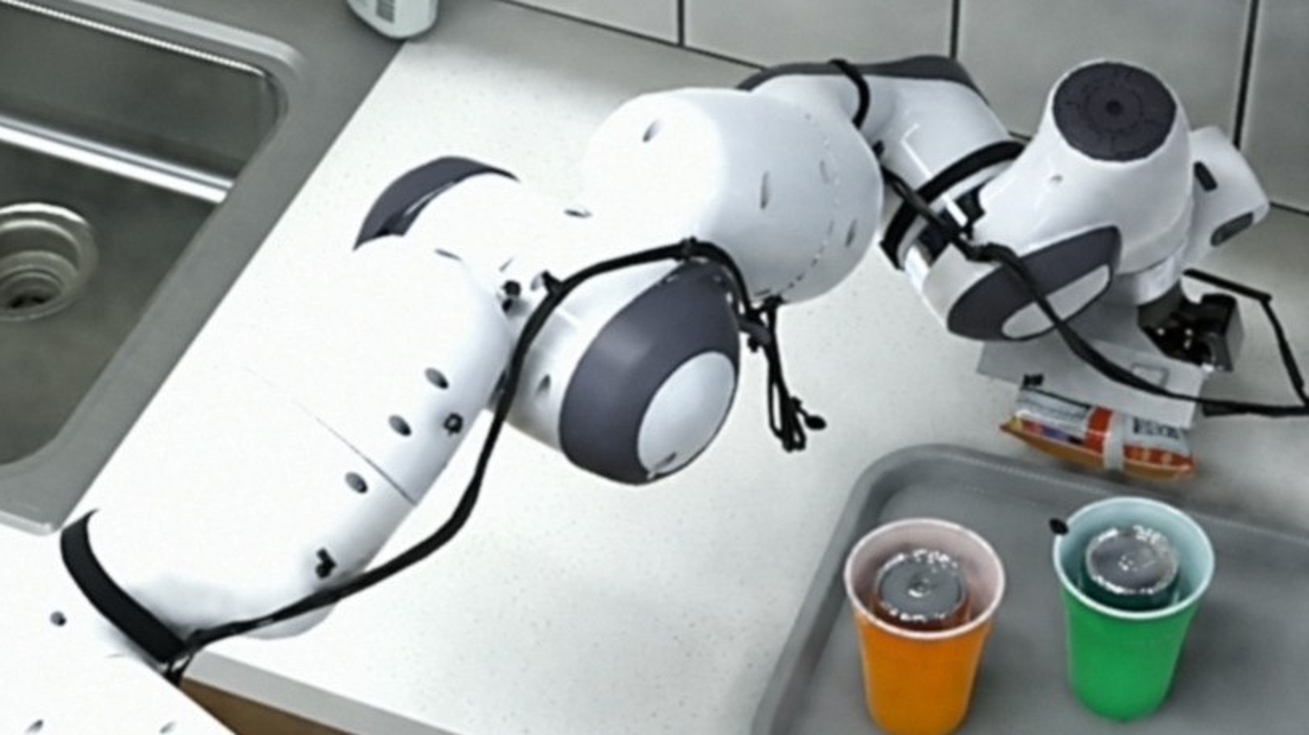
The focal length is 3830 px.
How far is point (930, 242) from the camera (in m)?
2.19
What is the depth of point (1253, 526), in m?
2.38
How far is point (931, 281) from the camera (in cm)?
219.6
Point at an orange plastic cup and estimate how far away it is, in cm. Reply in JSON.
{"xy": [912, 686], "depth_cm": 224.4}
